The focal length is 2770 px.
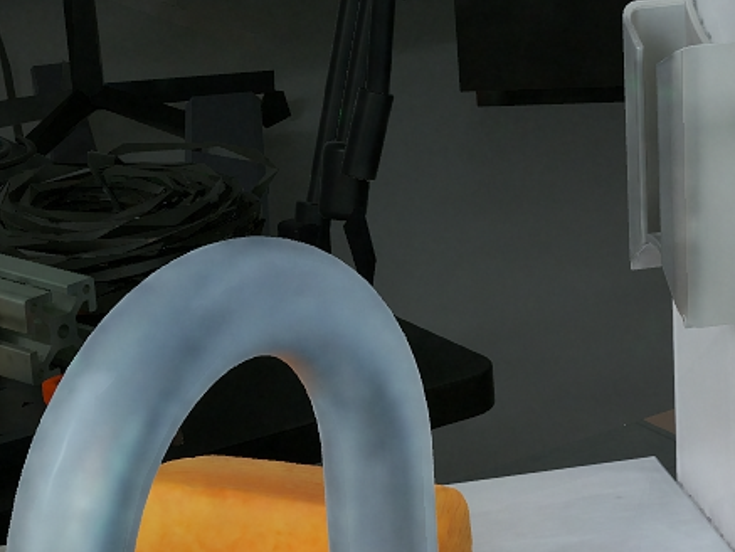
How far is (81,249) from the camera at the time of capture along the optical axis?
1.311 m

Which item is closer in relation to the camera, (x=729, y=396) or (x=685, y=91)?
(x=685, y=91)

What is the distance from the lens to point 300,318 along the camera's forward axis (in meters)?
0.449

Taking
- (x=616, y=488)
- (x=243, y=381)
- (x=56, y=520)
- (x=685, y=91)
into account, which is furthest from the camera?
(x=243, y=381)

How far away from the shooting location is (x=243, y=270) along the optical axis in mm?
439

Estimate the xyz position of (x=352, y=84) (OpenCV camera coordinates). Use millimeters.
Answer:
(-7, -92, 1339)

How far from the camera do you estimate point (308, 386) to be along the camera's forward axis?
47.4 centimetres

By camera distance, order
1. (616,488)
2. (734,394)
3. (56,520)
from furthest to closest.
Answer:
(616,488), (734,394), (56,520)

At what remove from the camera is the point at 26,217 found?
1.335m

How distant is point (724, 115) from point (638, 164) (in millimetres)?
40

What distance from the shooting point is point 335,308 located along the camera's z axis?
45.6 cm

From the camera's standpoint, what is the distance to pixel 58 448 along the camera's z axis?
16.46 inches

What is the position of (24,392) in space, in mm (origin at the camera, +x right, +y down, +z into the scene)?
(-148, 50, 1191)

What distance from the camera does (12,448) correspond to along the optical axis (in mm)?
1139

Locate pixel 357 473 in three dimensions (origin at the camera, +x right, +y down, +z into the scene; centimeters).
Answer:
(-0.2, 3.4, 48.1)

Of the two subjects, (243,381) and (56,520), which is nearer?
(56,520)

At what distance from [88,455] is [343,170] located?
2.986 feet

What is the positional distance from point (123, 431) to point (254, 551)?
0.571 ft

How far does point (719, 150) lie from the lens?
2.126 feet

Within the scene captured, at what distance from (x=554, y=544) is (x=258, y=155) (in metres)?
0.746

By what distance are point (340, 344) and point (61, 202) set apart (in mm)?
942

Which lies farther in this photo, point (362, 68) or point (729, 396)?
point (362, 68)

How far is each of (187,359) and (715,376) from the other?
0.303m
